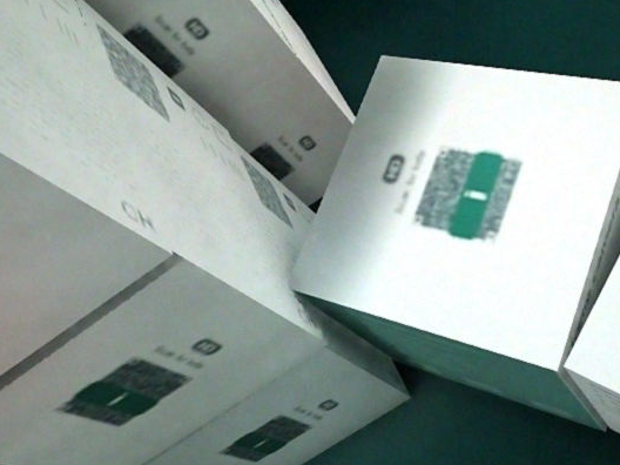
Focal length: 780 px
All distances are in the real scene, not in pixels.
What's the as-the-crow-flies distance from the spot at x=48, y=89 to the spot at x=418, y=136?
11.8 centimetres.
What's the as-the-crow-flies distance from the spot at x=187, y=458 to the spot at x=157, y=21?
15.0 centimetres.
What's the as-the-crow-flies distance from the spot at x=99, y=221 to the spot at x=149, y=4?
12.2 centimetres.
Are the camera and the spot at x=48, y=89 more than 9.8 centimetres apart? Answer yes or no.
Yes.
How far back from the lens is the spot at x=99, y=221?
15.7 centimetres.
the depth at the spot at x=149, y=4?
25.5 centimetres.
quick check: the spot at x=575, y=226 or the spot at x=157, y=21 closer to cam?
The spot at x=575, y=226.
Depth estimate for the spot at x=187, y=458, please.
27.7 centimetres.
